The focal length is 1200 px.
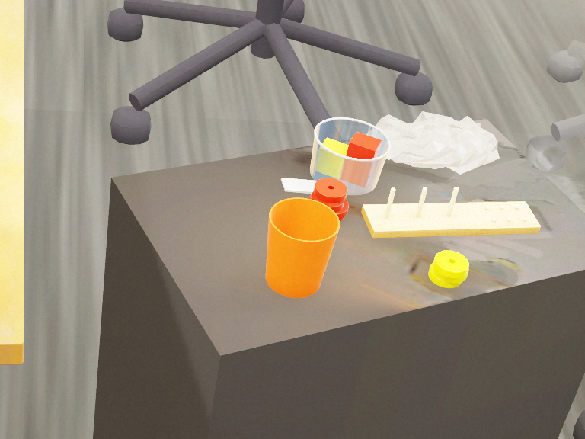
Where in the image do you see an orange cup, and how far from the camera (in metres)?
(305, 266), 1.283 metres

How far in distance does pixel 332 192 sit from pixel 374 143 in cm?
10.1

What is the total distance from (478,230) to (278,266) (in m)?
0.290

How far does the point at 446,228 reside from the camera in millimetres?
1441

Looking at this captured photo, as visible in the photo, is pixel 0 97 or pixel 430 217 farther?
pixel 430 217

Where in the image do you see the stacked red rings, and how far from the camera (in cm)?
[330, 191], 141.6 cm

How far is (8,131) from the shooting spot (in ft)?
3.442

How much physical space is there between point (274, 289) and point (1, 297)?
0.478 metres

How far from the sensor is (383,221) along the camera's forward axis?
4.702 feet

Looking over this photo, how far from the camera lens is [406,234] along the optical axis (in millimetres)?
1430

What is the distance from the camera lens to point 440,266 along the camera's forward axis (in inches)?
53.13

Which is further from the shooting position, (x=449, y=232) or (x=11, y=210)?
(x=449, y=232)

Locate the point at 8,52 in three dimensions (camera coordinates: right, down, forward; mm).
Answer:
(-272, -159, 1153)

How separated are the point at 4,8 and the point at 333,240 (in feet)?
1.357

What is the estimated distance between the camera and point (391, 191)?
1.415 m

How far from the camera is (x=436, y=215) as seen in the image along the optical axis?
4.788ft

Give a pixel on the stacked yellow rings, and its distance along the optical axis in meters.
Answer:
[442, 265], 1.351 meters

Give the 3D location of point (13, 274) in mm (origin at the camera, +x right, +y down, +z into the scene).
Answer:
(-209, 41, 903)

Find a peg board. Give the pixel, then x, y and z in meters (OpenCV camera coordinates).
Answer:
[415,224], at (0.147, 0.006, 1.438)

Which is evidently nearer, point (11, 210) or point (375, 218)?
point (11, 210)

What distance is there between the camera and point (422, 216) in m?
1.454

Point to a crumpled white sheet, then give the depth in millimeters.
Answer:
(429, 148), 1541 millimeters
